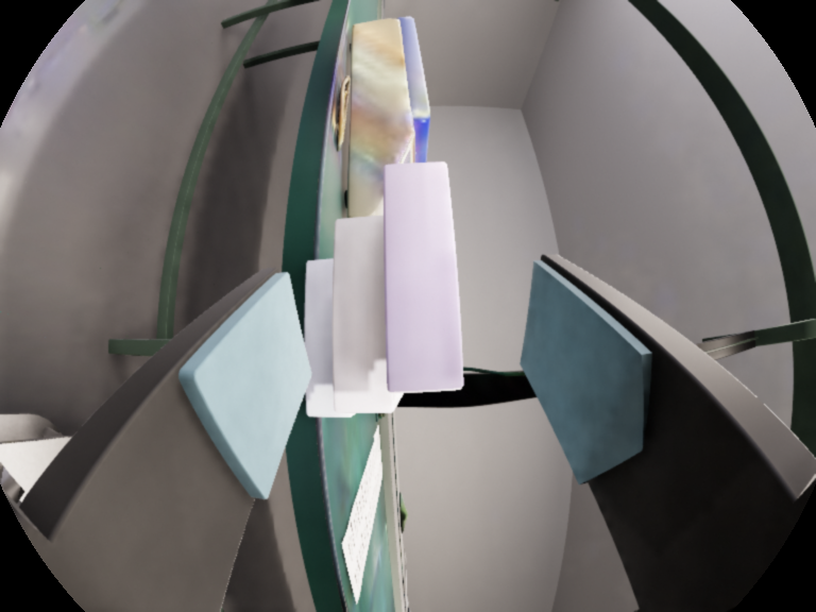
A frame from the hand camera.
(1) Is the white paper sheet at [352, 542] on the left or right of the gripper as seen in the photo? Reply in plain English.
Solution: Horizontally, the white paper sheet at [352, 542] is offset from the gripper to the left.
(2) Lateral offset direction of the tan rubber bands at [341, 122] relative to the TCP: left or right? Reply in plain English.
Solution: In the photo, the tan rubber bands at [341, 122] is found to the left of the gripper.
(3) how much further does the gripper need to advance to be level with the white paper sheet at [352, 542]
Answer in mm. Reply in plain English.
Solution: Counting only the direction the gripper points, the white paper sheet at [352, 542] is ahead of the jaw tips by 54mm.
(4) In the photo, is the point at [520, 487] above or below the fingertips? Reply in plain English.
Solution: The point at [520, 487] appears below the fingertips in the photo.
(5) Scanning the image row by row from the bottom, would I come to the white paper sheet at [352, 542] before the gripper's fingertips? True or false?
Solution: True.
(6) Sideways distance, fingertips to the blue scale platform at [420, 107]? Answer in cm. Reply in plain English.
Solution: Lining my fingers up with the blue scale platform at [420, 107] takes a sideways move of 1.8cm to the right.
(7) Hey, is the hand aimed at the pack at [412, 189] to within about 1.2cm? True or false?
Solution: false
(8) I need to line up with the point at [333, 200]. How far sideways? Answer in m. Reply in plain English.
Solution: The side-to-side move that centers the gripper on the point at [333, 200] is 0.071m to the left.
